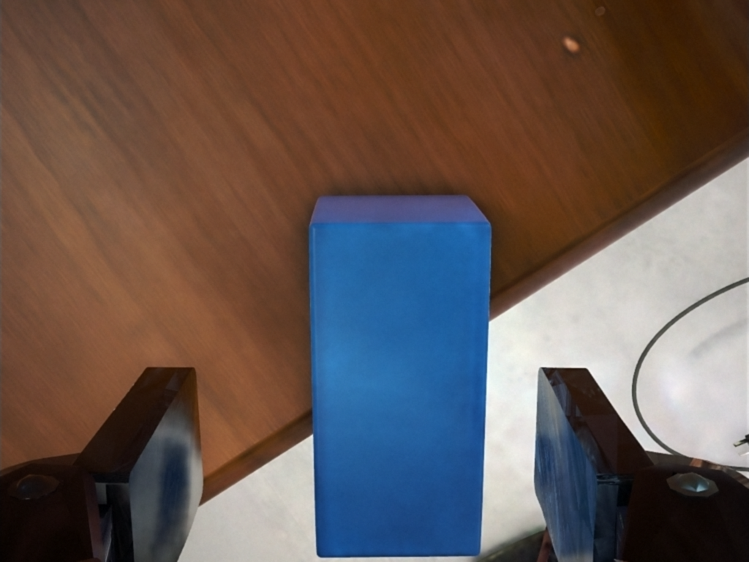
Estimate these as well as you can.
From the camera's perspective on the wrist, up or down to point at the blue arch block?
up
From the camera's perspective on the wrist, up or down to point at the spot at 532,180?
up
Please report the distance between the fingertips and the spot at 453,405. I need it in cm. Leave out the unit.
1.5
What's the approach-axis offset to the blue arch block from the fingertips, in cm? Leave out the unit.
0.5
